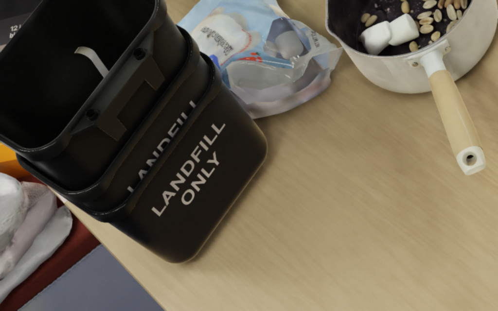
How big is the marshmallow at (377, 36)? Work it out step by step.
Actual size ≈ 2.7 cm
Endpoints: (372, 25), (383, 49)
Apparent size = √((383 − 372)² + (49 − 25)²) = 26 px
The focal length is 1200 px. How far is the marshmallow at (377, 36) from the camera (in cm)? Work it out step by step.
Distance = focal length × actual size ÷ apparent size = 1200 × 2.7 ÷ 26 = 124.6 cm
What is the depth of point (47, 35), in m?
1.12
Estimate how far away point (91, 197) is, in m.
1.09
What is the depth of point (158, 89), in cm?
109.5
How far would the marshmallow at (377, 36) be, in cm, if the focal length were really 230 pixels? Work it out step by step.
Distance = focal length × actual size ÷ apparent size = 230 × 2.7 ÷ 26 = 23.9 cm
